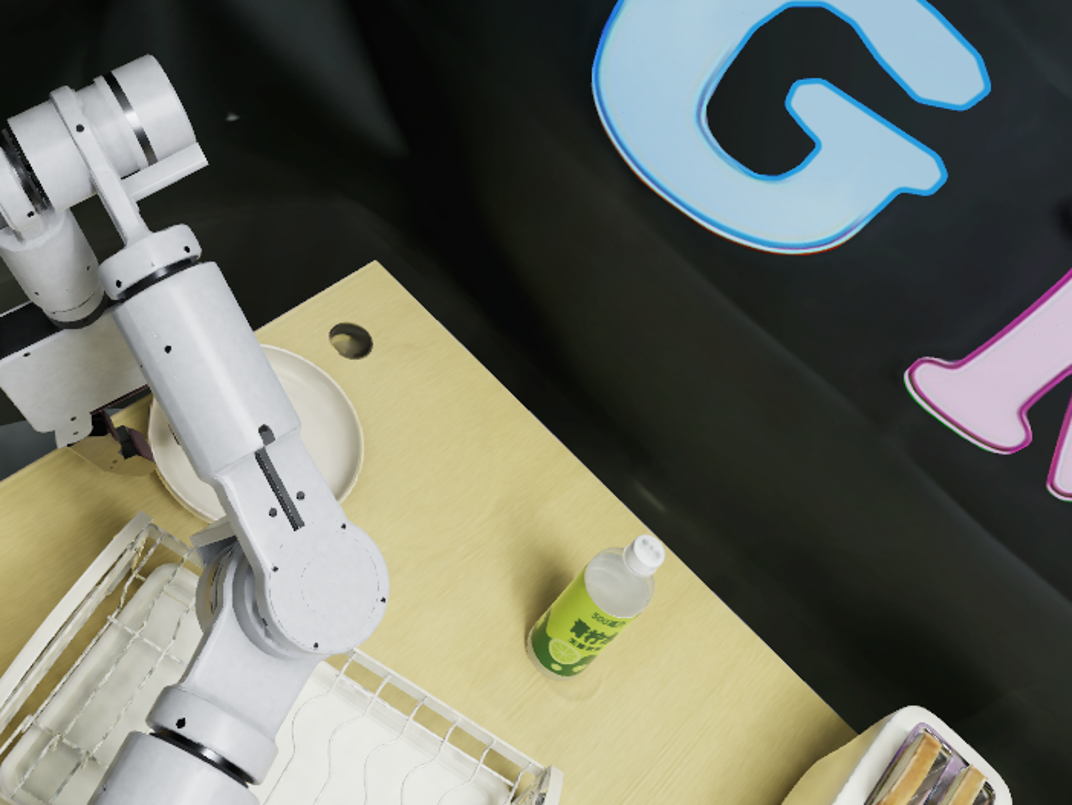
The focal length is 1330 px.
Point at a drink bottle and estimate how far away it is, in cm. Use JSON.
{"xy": [566, 632], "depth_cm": 121.8}
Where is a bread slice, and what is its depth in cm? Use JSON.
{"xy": [890, 798], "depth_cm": 108.4}
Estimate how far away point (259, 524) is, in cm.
82.0
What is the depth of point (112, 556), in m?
1.065
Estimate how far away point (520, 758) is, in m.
1.130
